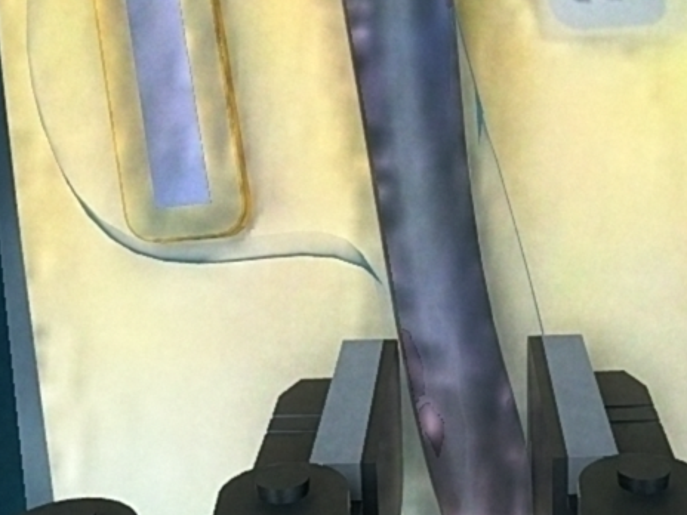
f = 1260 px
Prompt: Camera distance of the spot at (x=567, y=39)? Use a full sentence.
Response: The camera depth at the spot at (x=567, y=39) is 0.165 metres.

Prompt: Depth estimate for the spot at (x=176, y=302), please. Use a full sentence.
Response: In camera coordinates, the spot at (x=176, y=302) has a depth of 0.173 metres.

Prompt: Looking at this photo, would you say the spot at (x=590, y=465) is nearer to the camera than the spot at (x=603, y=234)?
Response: Yes.

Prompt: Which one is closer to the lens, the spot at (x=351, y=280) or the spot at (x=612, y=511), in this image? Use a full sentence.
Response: Between the spot at (x=612, y=511) and the spot at (x=351, y=280), the nearer to the camera turns out to be the spot at (x=612, y=511).

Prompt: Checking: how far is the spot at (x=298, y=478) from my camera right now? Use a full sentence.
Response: Looking through the camera, the spot at (x=298, y=478) is about 0.117 metres away.

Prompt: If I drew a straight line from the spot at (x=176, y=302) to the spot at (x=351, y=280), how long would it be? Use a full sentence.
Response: The estimated distance from the spot at (x=351, y=280) to the spot at (x=176, y=302) is 0.024 metres.

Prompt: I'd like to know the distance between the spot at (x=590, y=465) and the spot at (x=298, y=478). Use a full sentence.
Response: The direct distance between the spot at (x=590, y=465) and the spot at (x=298, y=478) works out to 0.027 metres.

